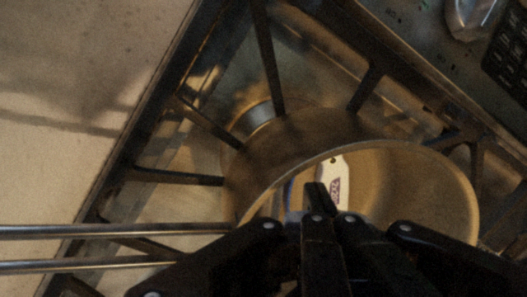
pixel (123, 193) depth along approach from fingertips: 0.144 meters
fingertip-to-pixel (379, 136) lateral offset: 0.046 meters right
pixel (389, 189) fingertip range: 0.168 meters
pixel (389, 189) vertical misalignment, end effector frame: 0.050 meters down
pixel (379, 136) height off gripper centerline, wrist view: 0.024 meters up
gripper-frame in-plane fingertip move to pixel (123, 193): 0.161 meters left / 0.058 meters down
